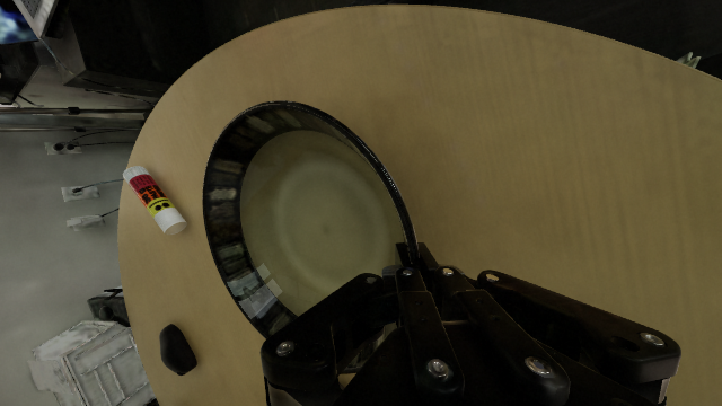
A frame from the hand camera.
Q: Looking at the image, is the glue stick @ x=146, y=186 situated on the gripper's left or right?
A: left
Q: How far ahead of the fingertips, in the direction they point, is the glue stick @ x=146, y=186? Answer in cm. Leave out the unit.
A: 21.2
